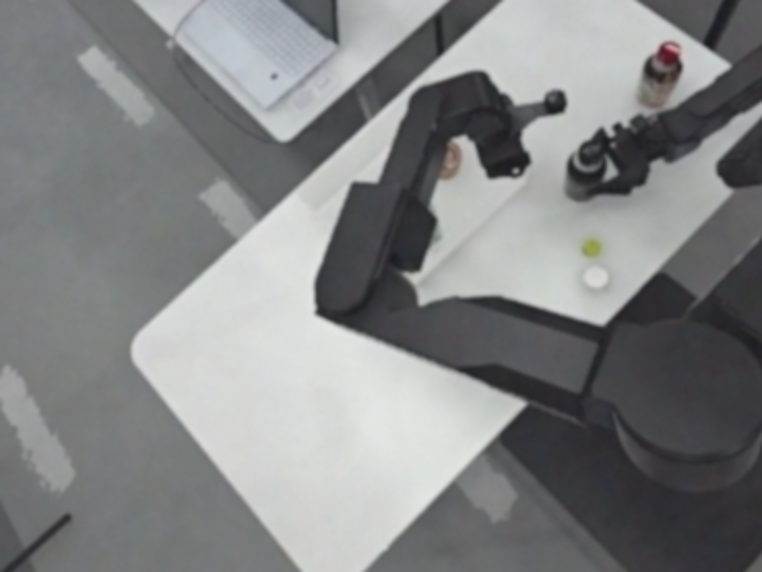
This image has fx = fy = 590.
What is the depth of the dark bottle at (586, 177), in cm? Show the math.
Actual span: about 6.4 cm
Opposite edges: (563, 172), (602, 181)
Apparent span = sqrt((602 - 563)^2 + (181 - 172)^2) = 40 px
Distance from the camera = focal length * actual span / apparent span = 590 * 6.4 / 40 = 94.4 cm
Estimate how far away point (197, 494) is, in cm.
177.5
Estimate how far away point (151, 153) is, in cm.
223.6
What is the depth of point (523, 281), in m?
1.038
